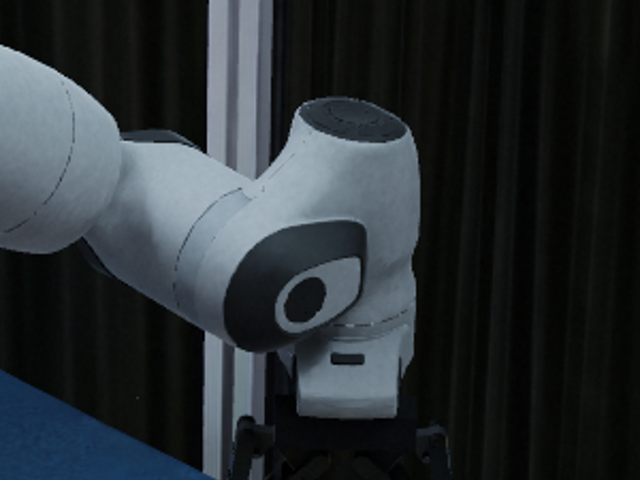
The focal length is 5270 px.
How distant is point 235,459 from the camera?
3.43m

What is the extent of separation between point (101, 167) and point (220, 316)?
0.20m

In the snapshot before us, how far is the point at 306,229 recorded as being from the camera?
326.0 centimetres

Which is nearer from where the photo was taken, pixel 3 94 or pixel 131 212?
pixel 3 94

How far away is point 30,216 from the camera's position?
3.06m

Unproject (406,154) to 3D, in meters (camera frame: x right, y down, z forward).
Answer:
(0.054, -0.053, 3.302)

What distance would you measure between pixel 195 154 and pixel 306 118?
7.8 centimetres

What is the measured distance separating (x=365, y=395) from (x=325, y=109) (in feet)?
0.59

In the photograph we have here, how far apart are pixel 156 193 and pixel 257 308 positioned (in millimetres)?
106

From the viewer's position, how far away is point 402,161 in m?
3.30

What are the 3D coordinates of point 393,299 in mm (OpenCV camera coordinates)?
(47, 38, 3344)

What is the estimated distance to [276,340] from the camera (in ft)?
10.72

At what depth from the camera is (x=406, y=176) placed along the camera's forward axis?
330.6 cm

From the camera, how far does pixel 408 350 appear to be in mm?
3369

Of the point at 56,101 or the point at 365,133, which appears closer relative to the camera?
the point at 56,101

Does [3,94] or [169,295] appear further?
[169,295]

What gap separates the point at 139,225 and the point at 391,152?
16.4 cm

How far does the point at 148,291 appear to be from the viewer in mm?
3310

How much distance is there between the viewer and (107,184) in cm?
309.5

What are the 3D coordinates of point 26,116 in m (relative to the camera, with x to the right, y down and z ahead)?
(-0.169, -0.071, 3.029)

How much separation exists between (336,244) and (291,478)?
0.22m
